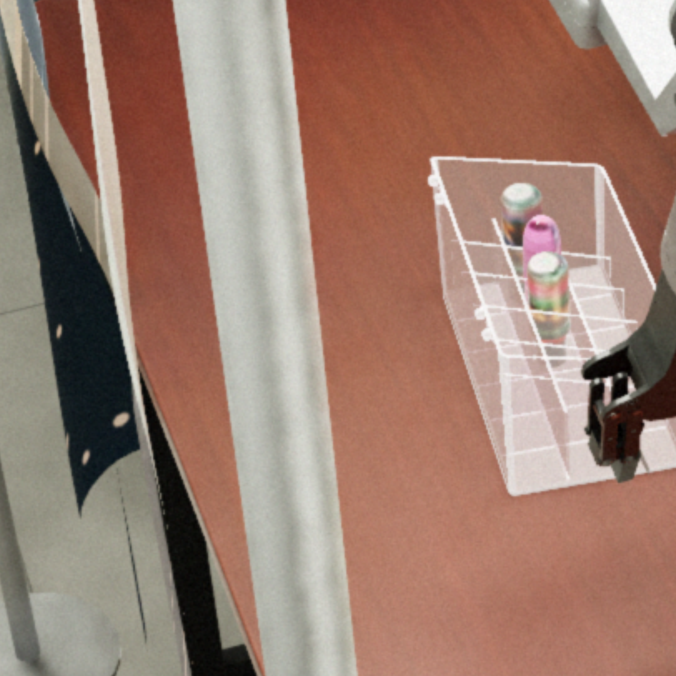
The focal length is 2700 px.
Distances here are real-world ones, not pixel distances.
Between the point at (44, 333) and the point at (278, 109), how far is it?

Best guess: 2.20 m.

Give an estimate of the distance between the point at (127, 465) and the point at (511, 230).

Just about 1.14 m.

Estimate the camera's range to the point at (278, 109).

It's about 0.53 m away.

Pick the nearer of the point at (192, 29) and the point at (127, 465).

That's the point at (192, 29).

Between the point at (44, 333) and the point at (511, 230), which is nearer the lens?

The point at (511, 230) is in front.

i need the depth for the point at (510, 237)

1.46 m.

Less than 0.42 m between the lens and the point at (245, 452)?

No.

